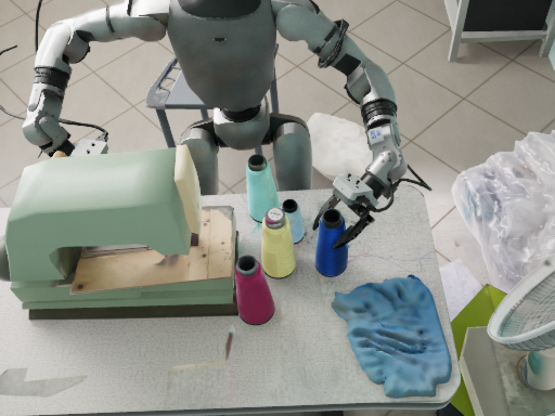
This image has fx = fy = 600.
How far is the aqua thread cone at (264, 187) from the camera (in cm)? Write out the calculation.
Physical span ~ 5.7 cm
Edge pixels: (247, 189), (275, 186)
Apparent span = sqrt((275 - 247)**2 + (189 - 186)**2) = 28 px
Distance from the camera = focal length * physical span / apparent span = 600 * 5.7 / 28 = 122.1 cm
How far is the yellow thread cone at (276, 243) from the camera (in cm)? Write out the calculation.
Physical span ~ 6.1 cm
Edge pixels: (262, 243), (293, 243)
Apparent span = 293 - 262 = 31 px
Distance from the camera = focal length * physical span / apparent span = 600 * 6.1 / 31 = 118.1 cm
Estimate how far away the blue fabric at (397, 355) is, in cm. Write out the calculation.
Physical span ~ 22.1 cm
Edge pixels: (376, 282), (410, 396)
Apparent span = sqrt((410 - 376)**2 + (396 - 282)**2) = 119 px
Distance from the camera = focal length * physical span / apparent span = 600 * 22.1 / 119 = 111.4 cm
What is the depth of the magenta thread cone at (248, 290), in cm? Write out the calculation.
Physical span ~ 6.0 cm
Edge pixels: (236, 294), (268, 286)
Apparent span = sqrt((268 - 236)**2 + (294 - 286)**2) = 33 px
Distance from the camera = focal length * physical span / apparent span = 600 * 6.0 / 33 = 109.1 cm
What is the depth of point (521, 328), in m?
1.058
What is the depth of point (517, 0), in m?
2.348
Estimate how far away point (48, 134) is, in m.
1.126
